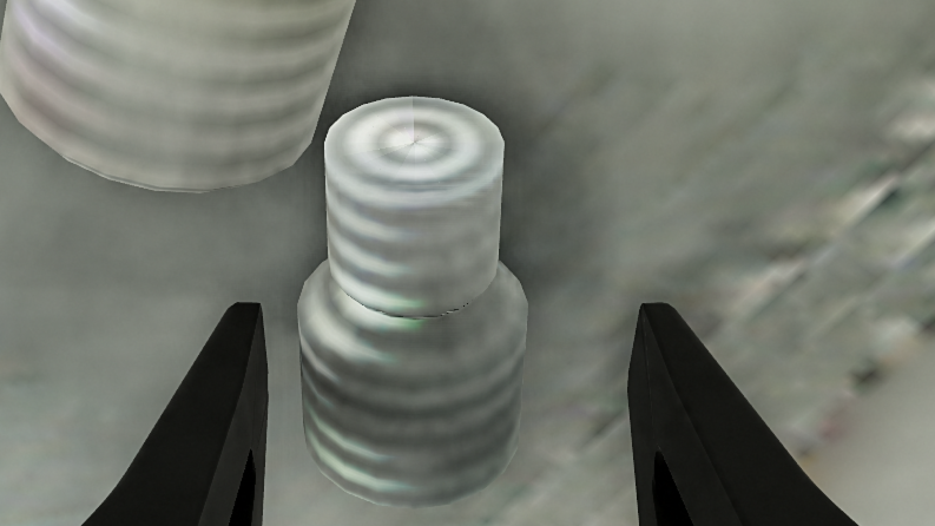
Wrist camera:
- I want to know how far the small white bottle @ column 392, row 331 is from the camera. Answer in centimetres.
= 12.6
- What's the end-to-end length of the small white bottle @ column 392, row 331, in centimetres?
= 4.2
- Can I get the width of the small white bottle @ column 392, row 331, in centimetres?
= 2.4
